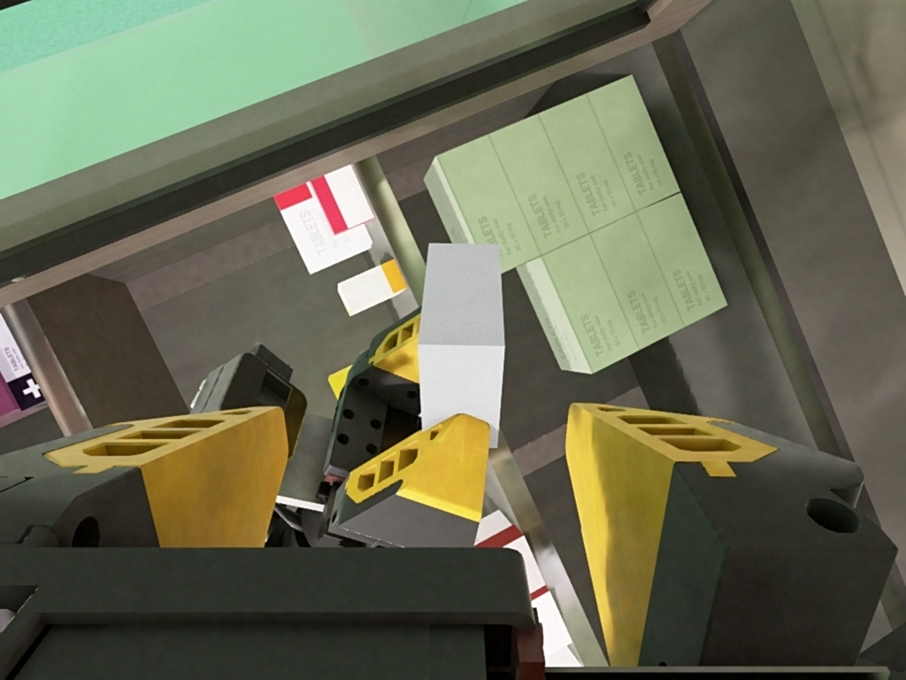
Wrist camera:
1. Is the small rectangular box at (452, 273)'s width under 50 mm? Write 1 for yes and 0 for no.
1
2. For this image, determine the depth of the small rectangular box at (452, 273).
Roughly 241 mm.
